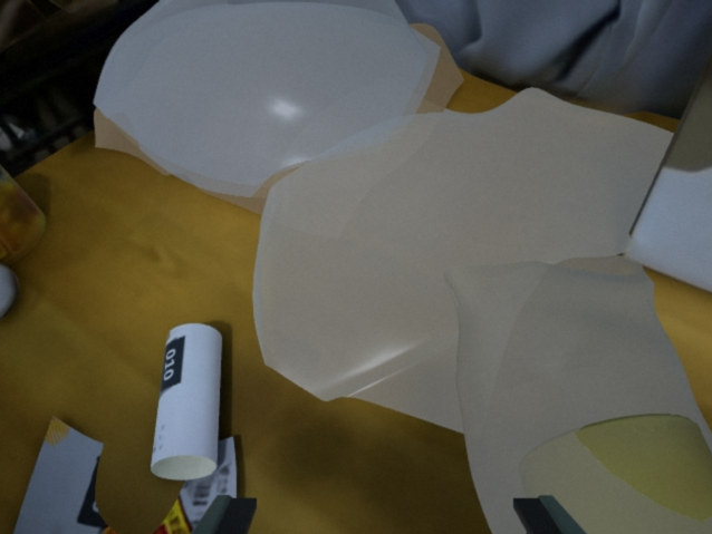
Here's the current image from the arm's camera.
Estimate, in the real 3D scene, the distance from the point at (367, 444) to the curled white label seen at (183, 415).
9.8 cm.

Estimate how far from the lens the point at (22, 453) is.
30.6 cm.

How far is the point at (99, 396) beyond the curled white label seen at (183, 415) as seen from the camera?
5.2 cm.

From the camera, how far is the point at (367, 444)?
28.7 cm.

